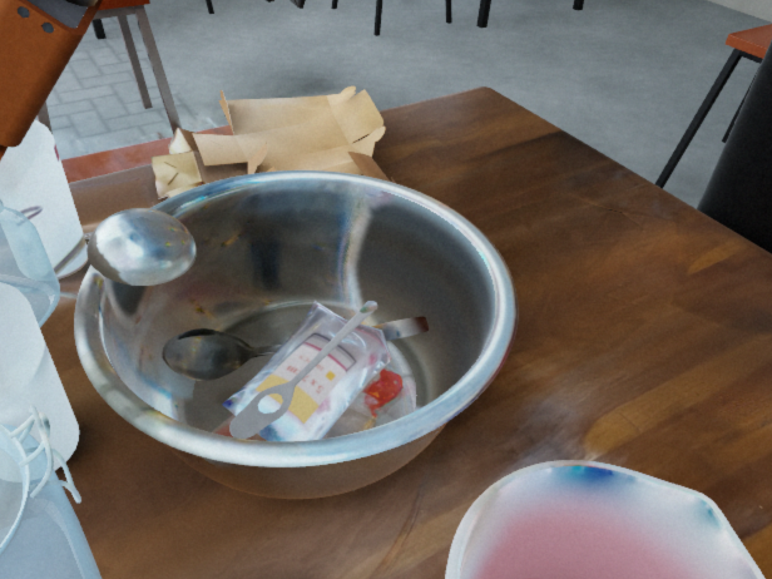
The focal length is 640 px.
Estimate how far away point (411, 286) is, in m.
0.482
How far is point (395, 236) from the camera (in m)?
0.477
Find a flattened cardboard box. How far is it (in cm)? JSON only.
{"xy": [270, 132], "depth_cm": 70.6}
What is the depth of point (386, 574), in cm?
35.4
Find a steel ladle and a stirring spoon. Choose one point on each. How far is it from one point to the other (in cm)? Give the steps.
Steel ladle: pixel (146, 257), depth: about 37.9 cm
Stirring spoon: pixel (246, 426), depth: about 39.8 cm
Offset in the image plane: about 11.8 cm
Depth offset = 39.8 - 37.9 = 1.9 cm
Total distance = sqrt(offset in the image plane^2 + depth offset^2) = sqrt(11.8^2 + 1.9^2) = 12.0 cm
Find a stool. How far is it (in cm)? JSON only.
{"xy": [127, 0], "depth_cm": 160.3}
